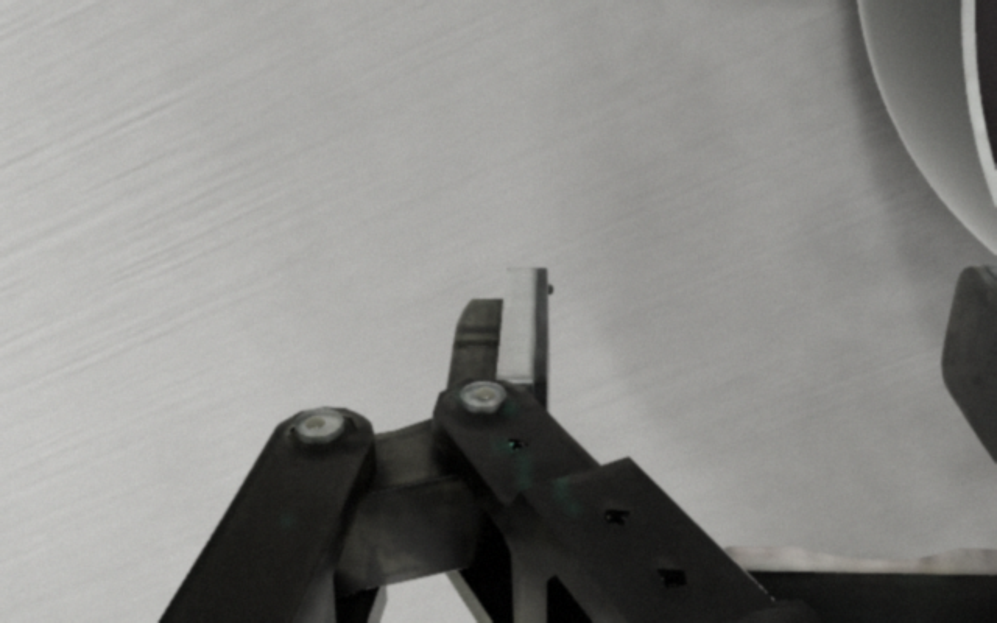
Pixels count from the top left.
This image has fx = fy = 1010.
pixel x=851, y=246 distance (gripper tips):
7in
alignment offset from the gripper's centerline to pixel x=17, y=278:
8in to the left, 3in down
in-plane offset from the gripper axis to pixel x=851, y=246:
3in to the right, 2in down
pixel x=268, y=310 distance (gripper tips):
8in
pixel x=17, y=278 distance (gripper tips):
10in
